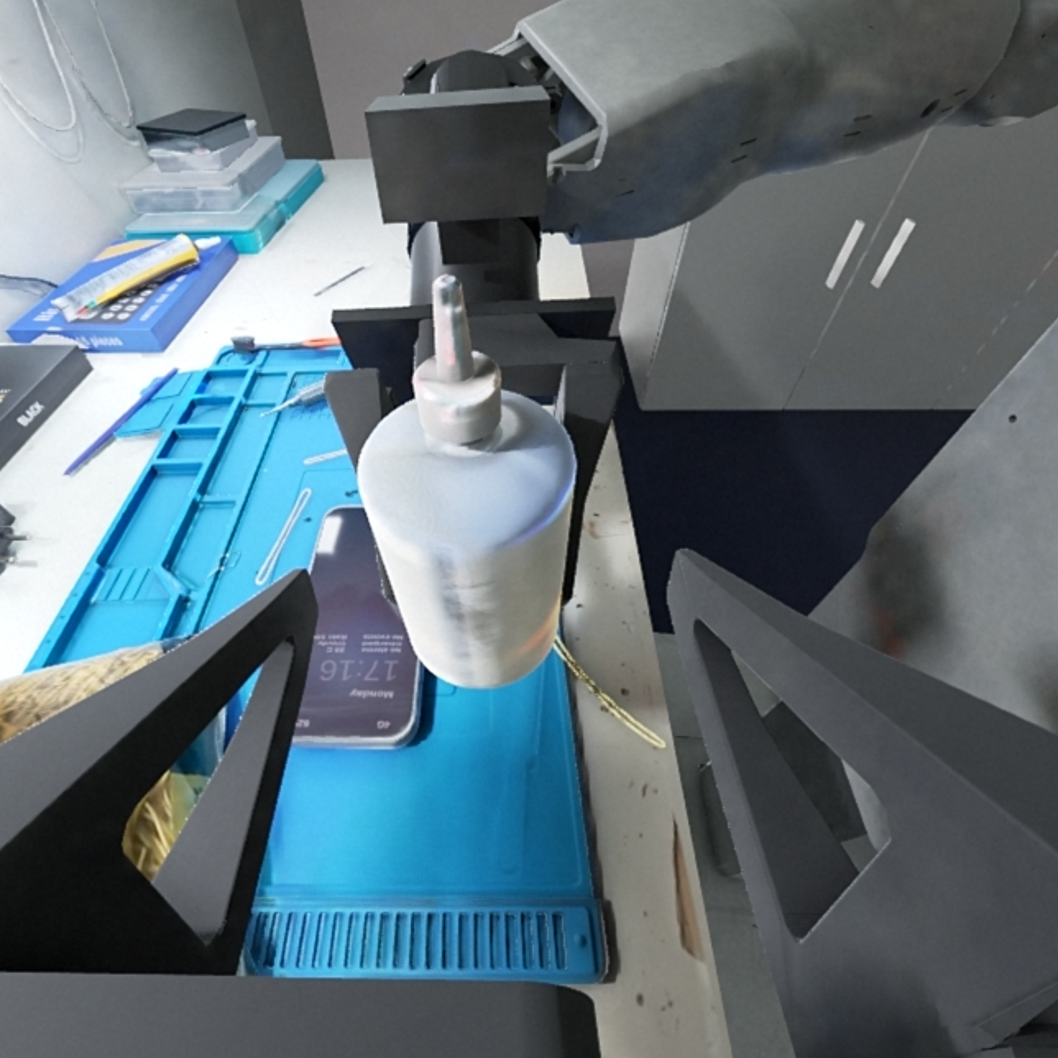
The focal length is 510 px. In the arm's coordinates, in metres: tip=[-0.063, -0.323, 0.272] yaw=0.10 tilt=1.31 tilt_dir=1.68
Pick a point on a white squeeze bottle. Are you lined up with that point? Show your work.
White squeeze bottle: at (478, 616)
Where the gripper would land if it went straight down: (496, 771)
Gap right in the picture ≈ -0.003 m
Gap up in the picture ≈ 0.007 m
Picture right, in the arm's axes = (cos(yaw), sin(yaw)) = (cos(0.10), sin(0.10)) = (0.995, 0.100)
Picture up, in the arm's axes = (-sin(yaw), cos(yaw)) = (-0.100, 0.995)
Move = gap right * picture right + gap up * picture up = -0.003 * (0.995, 0.100) + 0.007 * (-0.100, 0.995) = (-0.004, 0.007) m
Goal = tip + move = (-0.063, -0.323) + (-0.004, 0.007) = (-0.067, -0.316) m
Length of the move = sqrt((-0.004)^2 + 0.007^2) = 0.008 m
Lined up (within 0.02 m)? 0.008 < 0.02, so yes
